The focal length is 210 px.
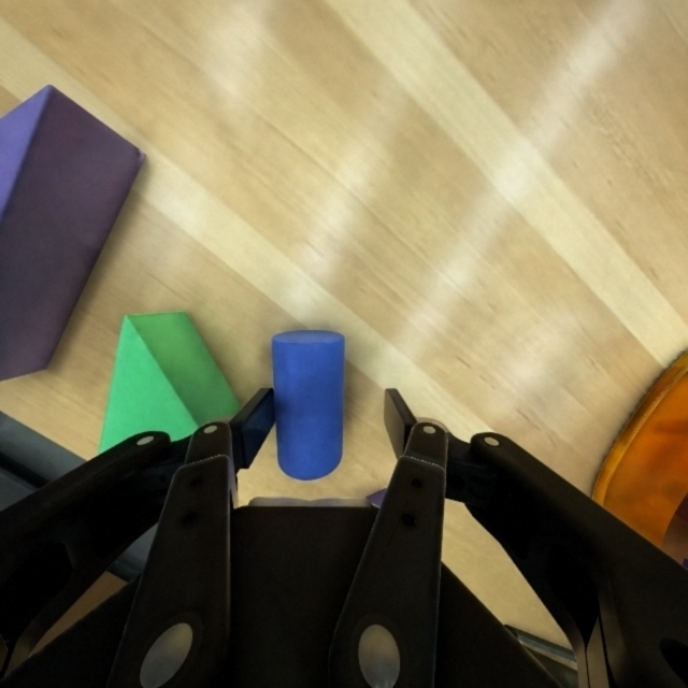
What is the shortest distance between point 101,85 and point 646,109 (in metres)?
0.285

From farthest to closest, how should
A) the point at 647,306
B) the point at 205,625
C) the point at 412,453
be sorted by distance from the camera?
1. the point at 647,306
2. the point at 412,453
3. the point at 205,625

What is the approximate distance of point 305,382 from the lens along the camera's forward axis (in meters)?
0.099

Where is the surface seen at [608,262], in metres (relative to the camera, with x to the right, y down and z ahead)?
(0.161, -0.049, 0.128)

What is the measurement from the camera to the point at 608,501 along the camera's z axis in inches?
6.08

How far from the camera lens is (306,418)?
4.07 inches

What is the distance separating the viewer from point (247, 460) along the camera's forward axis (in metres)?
0.088

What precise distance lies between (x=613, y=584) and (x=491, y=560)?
216mm

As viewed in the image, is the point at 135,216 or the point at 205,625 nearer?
the point at 205,625

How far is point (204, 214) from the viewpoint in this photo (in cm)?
12.0

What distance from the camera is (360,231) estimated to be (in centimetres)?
12.3

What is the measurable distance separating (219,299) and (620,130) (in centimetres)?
24.3

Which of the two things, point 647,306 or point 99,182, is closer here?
point 99,182

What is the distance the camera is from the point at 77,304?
0.425 feet

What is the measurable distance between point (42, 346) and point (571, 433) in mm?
353

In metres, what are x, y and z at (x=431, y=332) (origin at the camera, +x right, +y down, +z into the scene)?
(0.056, -0.007, 0.136)

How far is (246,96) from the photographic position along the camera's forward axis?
10.9cm

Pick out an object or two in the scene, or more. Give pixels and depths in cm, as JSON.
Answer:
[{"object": "blue cylinder", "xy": [301, 381], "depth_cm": 9.9}]
